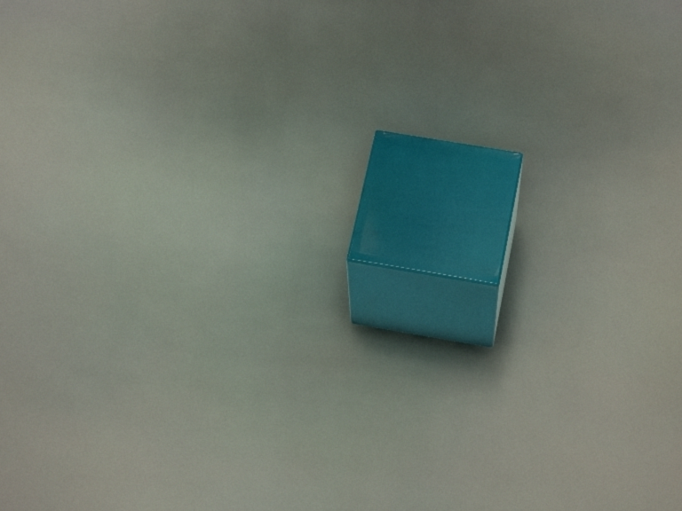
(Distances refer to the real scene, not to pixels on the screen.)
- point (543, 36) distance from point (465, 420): 12.3 centimetres
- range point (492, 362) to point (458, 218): 4.7 centimetres
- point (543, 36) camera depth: 54.5 centimetres
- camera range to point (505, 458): 48.7 centimetres
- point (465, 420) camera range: 49.2 centimetres
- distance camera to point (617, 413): 49.2 centimetres
